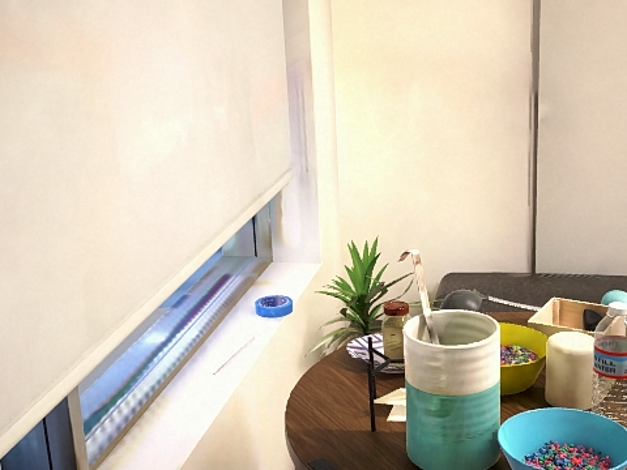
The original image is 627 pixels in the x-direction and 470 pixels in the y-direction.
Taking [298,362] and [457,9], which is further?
[457,9]

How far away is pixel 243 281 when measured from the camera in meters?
2.63

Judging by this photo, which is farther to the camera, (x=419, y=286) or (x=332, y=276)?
(x=332, y=276)

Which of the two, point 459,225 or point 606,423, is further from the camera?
point 459,225

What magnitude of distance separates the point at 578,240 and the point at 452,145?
1.532 feet

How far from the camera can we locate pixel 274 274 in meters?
2.72

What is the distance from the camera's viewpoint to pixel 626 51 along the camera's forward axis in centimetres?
266.6

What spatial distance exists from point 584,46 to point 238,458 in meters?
1.50

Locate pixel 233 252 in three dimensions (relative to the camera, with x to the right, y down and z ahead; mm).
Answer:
(-237, 52, 2843)

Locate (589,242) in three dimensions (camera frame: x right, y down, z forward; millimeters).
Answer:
(818, 21, 2849)

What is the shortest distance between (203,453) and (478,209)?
4.465 feet

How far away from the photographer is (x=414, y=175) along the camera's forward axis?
9.580 feet

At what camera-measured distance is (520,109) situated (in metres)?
2.79

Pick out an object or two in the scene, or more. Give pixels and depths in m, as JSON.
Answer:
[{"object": "black wire stand", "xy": [371, 349], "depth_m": 1.493}, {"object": "tall white teal canister", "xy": [435, 417], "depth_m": 1.282}, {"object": "blue bowl", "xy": [580, 431], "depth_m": 1.322}, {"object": "potted plant", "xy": [355, 274], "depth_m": 2.693}, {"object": "clear water bottle", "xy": [619, 359], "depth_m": 1.333}]

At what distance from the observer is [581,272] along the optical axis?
288.2cm

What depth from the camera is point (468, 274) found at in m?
2.95

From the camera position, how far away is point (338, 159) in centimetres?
296.2

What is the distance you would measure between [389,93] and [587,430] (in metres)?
1.70
